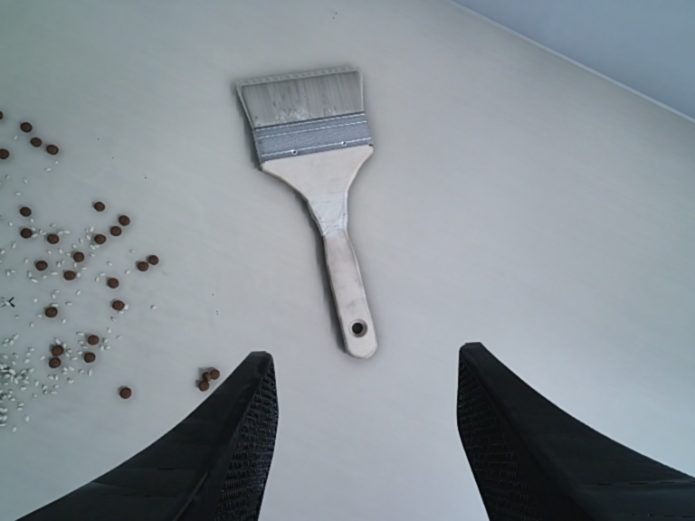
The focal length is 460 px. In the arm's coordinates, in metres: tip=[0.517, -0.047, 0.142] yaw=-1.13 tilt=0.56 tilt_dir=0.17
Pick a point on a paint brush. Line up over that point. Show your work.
Paint brush: at (312, 109)
Going straight down, the gripper lands at: (310, 350)
Offset right in the image ≈ 0.004 m
Offset up in the image ≈ 0.189 m
Image right, in the arm's axes = (cos(yaw), sin(yaw)) = (cos(-1.13), sin(-1.13)) = (0.427, -0.904)
Image up, in the arm's axes = (-sin(yaw), cos(yaw)) = (0.904, 0.427)
Move = offset right × image right + offset up × image up = 0.004 × (0.427, -0.904) + 0.189 × (0.904, 0.427) = (0.173, 0.077) m
Goal = tip + move = (0.517, -0.047) + (0.173, 0.077) = (0.690, 0.030) m
Length of the move = √(0.173² + 0.077²) = 0.189 m
Lined up already (within 0.02 m)? 0.189 ≥ 0.02, so no
